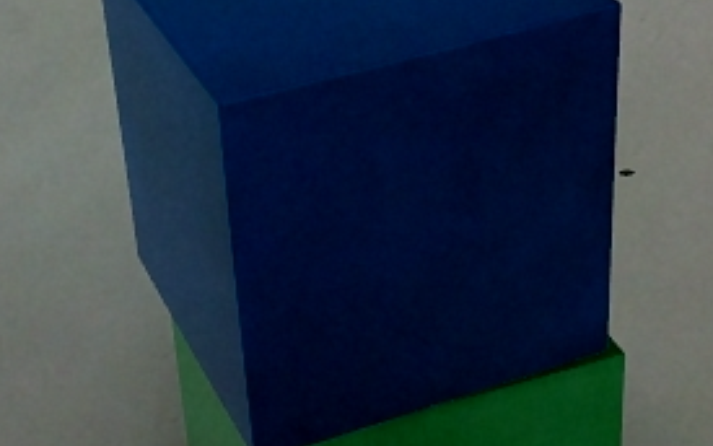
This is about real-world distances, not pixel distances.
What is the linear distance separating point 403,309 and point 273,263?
20 millimetres

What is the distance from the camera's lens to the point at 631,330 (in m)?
0.298

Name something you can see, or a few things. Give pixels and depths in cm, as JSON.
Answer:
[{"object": "blue cube", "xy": [390, 35], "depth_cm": 18.2}]

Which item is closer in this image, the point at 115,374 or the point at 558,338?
the point at 558,338

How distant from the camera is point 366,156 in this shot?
18.1 cm

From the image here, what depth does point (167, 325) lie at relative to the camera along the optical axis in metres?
0.306

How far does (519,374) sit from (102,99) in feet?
0.652

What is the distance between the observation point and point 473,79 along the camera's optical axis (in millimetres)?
182

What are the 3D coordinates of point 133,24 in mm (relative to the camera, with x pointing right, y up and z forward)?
(-28, 25, 199)

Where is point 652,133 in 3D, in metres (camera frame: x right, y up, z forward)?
(0.065, 0.020, 0.357)

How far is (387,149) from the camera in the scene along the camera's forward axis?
182 millimetres

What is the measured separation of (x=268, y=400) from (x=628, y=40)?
226 millimetres

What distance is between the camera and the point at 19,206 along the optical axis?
13.55 inches

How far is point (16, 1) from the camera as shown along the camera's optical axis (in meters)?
0.432

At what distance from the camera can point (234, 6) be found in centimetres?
19.0

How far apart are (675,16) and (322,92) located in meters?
0.247
